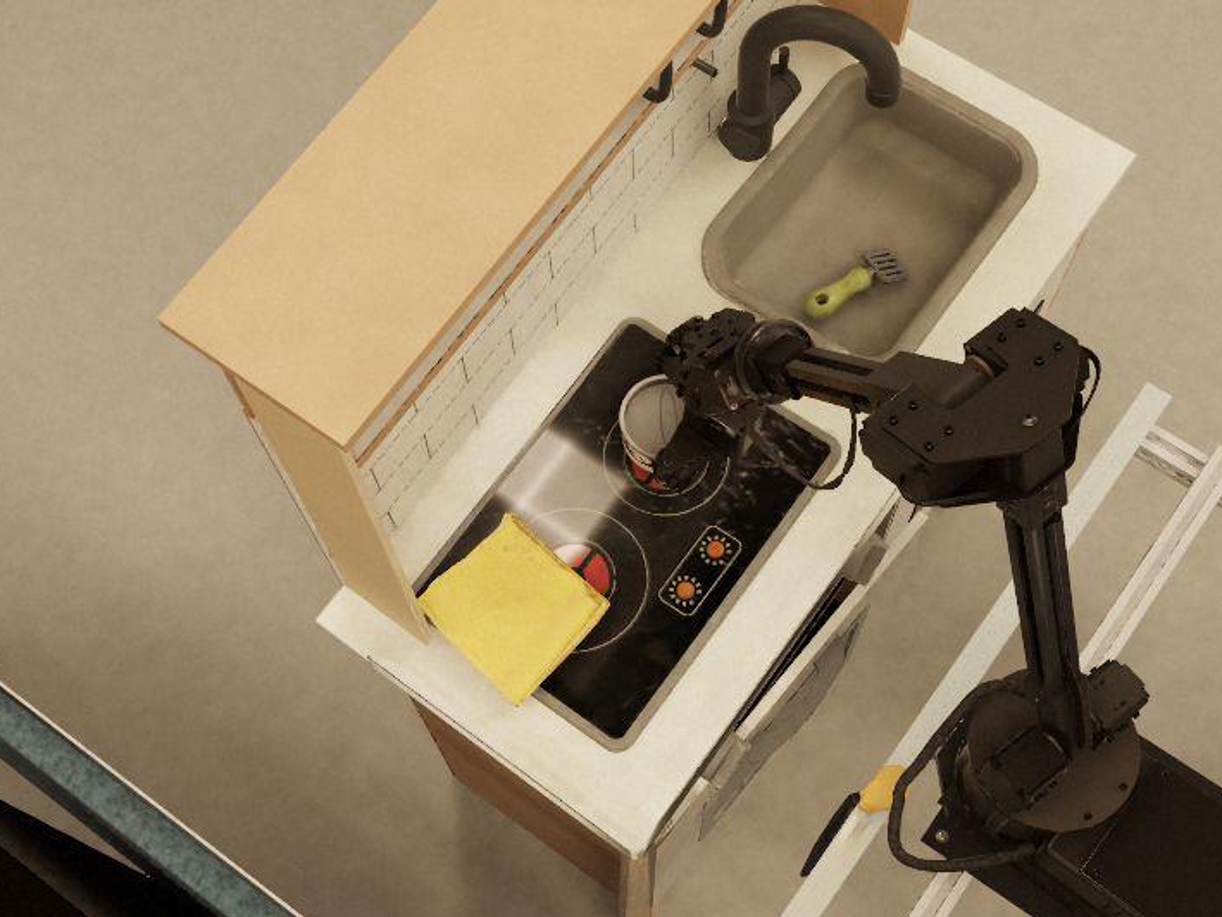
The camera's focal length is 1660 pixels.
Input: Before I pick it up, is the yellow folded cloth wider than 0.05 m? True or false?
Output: True.
